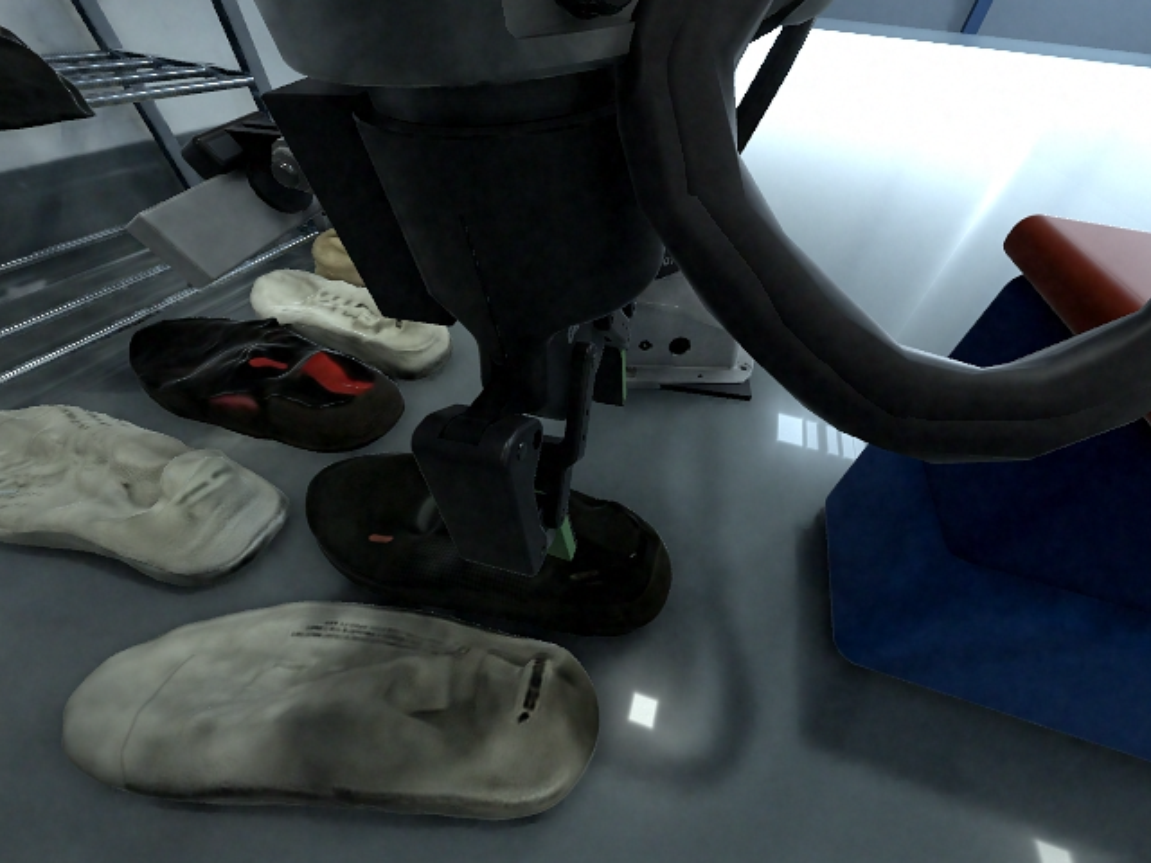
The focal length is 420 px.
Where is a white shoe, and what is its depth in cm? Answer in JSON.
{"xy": [211, 741], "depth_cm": 19.5}
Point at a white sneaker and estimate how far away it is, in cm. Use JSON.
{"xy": [124, 500], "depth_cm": 29.7}
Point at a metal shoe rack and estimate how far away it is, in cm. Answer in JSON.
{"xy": [128, 78], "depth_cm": 40.5}
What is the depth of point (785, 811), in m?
0.224
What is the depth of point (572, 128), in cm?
7.9
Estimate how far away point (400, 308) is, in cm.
13.4
